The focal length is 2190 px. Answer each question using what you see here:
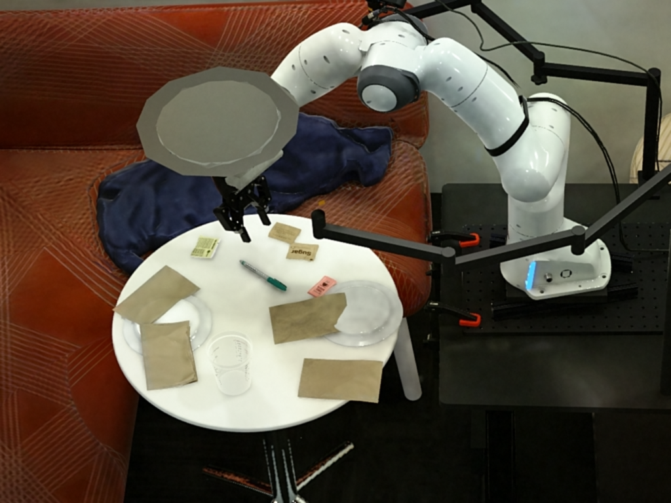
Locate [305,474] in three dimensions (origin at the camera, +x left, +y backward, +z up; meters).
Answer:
(0.069, -5.093, -0.518)

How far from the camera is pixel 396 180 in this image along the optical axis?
17.314ft

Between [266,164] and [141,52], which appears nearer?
[266,164]

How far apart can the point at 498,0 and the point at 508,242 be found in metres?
0.995

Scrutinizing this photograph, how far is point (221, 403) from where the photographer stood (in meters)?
4.444

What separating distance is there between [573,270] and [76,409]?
116.3 centimetres

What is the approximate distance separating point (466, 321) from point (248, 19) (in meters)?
1.115

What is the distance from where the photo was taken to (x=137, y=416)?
537.8 centimetres

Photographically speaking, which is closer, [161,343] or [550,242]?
[550,242]

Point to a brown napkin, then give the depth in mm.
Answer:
(334, 380), 4466 mm

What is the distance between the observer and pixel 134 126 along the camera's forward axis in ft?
17.695

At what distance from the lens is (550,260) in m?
4.390

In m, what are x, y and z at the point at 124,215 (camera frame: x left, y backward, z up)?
(0.495, -5.147, 0.084)

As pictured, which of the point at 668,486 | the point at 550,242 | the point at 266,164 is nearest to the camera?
the point at 550,242

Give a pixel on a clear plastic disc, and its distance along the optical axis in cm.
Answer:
[364, 306], 458.6 cm

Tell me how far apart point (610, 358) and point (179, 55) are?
142.2 cm

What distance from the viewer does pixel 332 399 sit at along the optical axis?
443.4 cm

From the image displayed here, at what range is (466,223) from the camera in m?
4.679

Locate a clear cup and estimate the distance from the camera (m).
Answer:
[236, 376], 4.406 m

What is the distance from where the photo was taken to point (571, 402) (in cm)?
432.2
